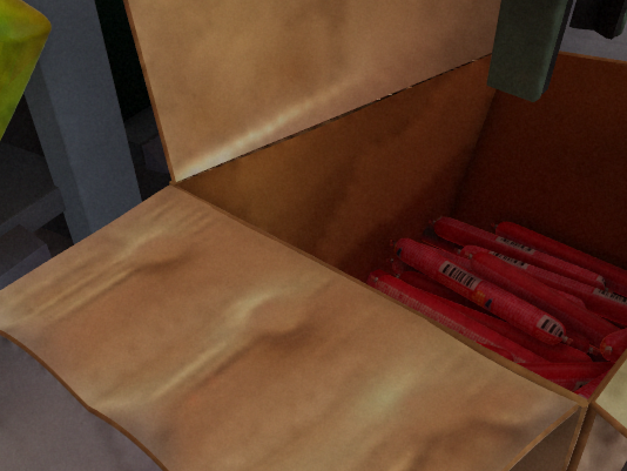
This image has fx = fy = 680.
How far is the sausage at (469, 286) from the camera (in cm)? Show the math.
Real span ≈ 14.9 cm
Opposite edges: (389, 242), (571, 342)
Span in the image = √((571 - 389)² + (342 - 242)²) = 208 px
Depth = focal length × real span / span in the image = 680 × 14.9 / 208 = 48.7 cm
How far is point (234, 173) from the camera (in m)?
0.36
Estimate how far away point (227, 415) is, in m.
0.23
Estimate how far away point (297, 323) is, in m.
0.25
